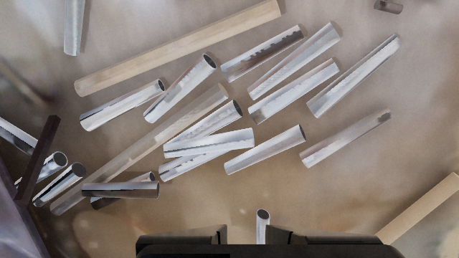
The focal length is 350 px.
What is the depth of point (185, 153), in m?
0.151
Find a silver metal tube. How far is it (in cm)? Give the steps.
Pixel: (310, 79)
Opposite edges: (251, 117), (337, 65)
Span in pixels = √((337 - 251)² + (117 - 65)²) = 100 px
Actual span ≈ 4.0 cm
Depth = focal length × actual span / span in pixels = 350 × 4.0 / 100 = 14.0 cm
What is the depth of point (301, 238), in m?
0.099
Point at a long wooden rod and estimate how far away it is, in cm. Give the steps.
Pixel: (132, 69)
Opposite edges: (75, 89), (278, 6)
Span in pixels = √((278 - 75)² + (89 - 6)²) = 219 px
Actual span ≈ 8.8 cm
Depth = focal length × actual span / span in pixels = 350 × 8.8 / 219 = 14.1 cm
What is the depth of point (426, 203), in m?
0.165
